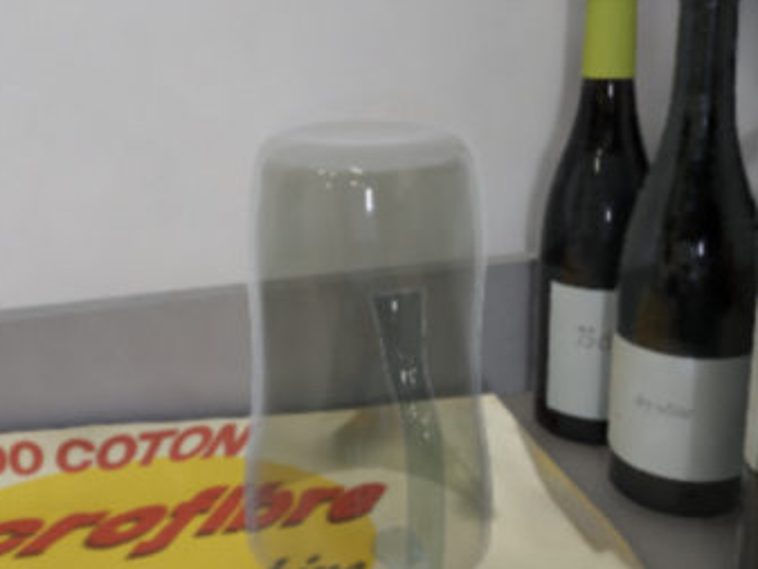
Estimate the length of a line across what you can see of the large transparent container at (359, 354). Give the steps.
Actual span ~ 10.8 cm
Edges: (254, 354), (478, 354)
Apparent span = 478 - 254 = 224 px
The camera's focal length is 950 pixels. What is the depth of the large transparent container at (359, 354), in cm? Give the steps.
Depth = focal length * actual span / apparent span = 950 * 10.8 / 224 = 45.8 cm
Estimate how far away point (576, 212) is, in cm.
57.5
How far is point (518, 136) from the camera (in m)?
0.655
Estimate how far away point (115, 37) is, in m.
0.565
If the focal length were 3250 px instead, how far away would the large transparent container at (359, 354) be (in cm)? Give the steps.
Depth = focal length * actual span / apparent span = 3250 * 10.8 / 224 = 156.7 cm
